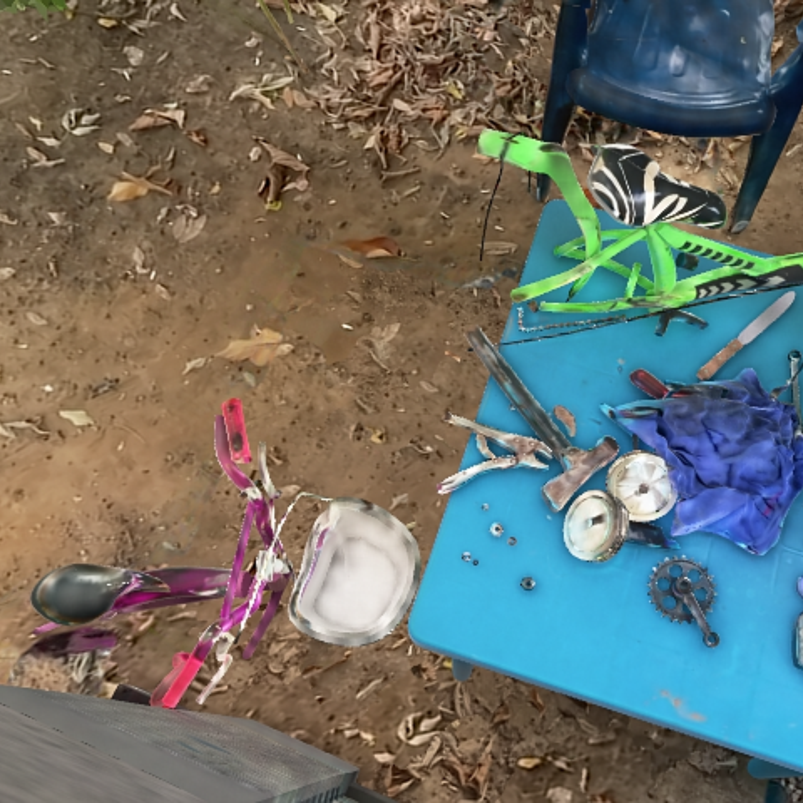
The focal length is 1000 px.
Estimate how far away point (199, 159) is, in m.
2.475
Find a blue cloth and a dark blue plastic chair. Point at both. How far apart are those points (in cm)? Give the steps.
Blue cloth: at (758, 445), depth ≈ 137.3 cm
Dark blue plastic chair: at (613, 54), depth ≈ 207.8 cm
Gap across the image ≈ 78.8 cm
Depth gap = 207.8 - 137.3 = 70.5 cm
Straight-line distance = sqrt(gap across the image^2 + depth gap^2) = sqrt(78.8^2 + 70.5^2) = 105.7 cm
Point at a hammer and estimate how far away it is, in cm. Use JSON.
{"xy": [604, 452], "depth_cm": 143.1}
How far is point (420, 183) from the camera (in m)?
2.434
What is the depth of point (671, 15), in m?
2.117
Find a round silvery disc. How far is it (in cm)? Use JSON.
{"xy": [648, 501], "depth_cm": 138.7}
